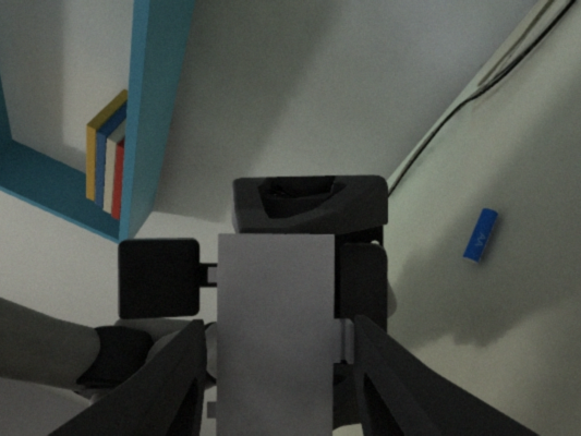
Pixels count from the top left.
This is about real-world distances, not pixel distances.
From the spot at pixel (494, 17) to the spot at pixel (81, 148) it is 0.82 m.
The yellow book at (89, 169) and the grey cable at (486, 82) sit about 0.66 m from each other.
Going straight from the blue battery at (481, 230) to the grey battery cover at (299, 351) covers 0.31 m.
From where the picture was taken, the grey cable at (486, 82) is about 0.52 m away.
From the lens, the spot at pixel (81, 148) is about 0.91 m away.
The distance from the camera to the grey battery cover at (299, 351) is 0.11 m.
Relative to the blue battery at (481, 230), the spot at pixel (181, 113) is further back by 0.40 m.
